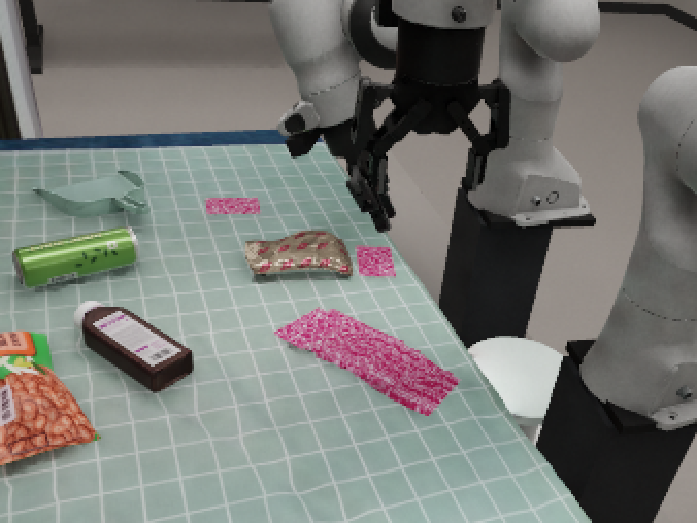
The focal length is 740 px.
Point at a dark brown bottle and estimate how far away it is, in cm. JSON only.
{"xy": [159, 371], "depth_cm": 85.1}
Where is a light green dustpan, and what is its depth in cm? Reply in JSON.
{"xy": [100, 192], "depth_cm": 121.3}
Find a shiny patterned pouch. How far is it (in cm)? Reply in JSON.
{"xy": [318, 256], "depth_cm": 109.3}
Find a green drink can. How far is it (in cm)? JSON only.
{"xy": [60, 256], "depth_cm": 98.3}
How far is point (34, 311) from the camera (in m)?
0.96
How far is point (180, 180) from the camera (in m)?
1.29
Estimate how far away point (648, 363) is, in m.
0.90
